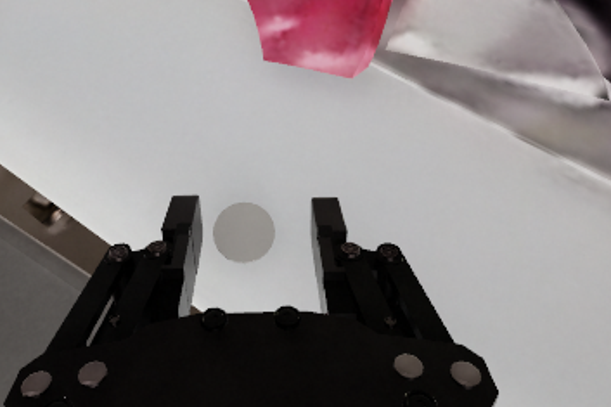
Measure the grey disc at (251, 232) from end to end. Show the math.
Physical span ≈ 2.3 cm
Endpoints: (212, 232), (274, 232)
Span in the image = 274 - 212 = 62 px
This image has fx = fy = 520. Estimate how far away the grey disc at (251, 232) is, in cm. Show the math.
Depth = focal length * physical span / span in the image = 520 * 2.3 / 62 = 19.3 cm
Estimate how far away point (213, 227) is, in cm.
19.1
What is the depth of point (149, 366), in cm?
10.0
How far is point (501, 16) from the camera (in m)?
0.216
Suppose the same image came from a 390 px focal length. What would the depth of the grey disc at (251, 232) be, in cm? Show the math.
Depth = focal length * physical span / span in the image = 390 * 2.3 / 62 = 14.5 cm
